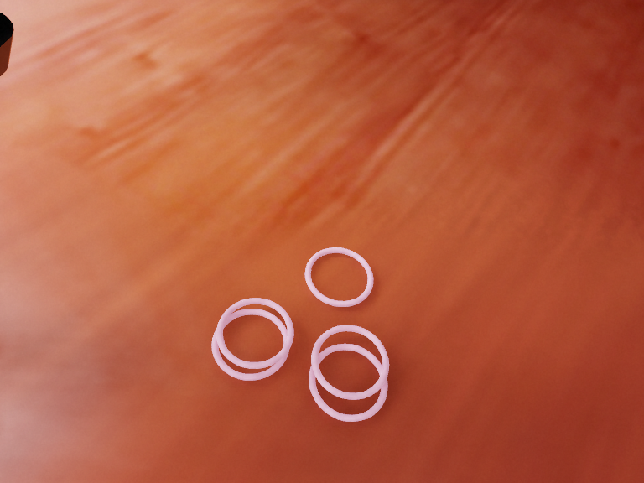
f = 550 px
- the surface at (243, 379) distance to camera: 136 millimetres.
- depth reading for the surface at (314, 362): 138 millimetres.
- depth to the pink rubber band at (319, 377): 135 millimetres.
